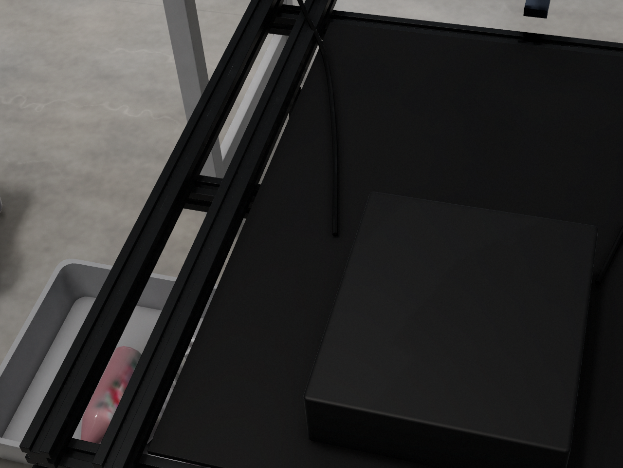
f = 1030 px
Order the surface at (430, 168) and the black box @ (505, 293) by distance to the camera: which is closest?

black box @ (505, 293)

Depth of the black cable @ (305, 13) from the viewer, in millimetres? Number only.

1326

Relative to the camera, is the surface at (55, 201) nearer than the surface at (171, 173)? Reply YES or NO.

NO

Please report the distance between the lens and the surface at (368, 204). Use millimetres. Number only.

1051

